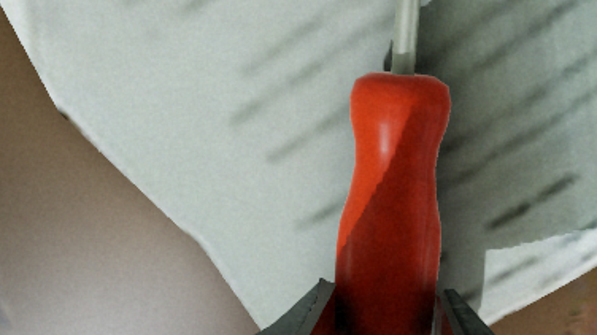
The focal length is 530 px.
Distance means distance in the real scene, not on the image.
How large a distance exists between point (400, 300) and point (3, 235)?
0.438 feet

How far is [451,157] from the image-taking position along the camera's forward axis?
5.75 inches

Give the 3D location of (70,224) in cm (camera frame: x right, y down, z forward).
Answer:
(-7.0, 1.9, 18.3)

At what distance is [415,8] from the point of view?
0.402 ft

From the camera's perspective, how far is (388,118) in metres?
0.120

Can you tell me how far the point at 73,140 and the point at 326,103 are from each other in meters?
0.079

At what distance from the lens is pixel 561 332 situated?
0.161 meters

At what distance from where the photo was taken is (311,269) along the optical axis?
0.545 ft

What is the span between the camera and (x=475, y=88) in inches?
5.48

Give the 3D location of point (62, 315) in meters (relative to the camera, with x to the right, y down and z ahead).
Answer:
(-0.078, 0.051, 0.195)

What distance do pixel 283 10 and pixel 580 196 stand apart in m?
0.099

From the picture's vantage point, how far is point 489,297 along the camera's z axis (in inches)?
6.22

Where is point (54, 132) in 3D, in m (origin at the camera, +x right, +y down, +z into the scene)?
(-0.070, -0.010, 0.175)

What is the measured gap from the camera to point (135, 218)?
0.178 m

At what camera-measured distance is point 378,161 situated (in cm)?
12.5
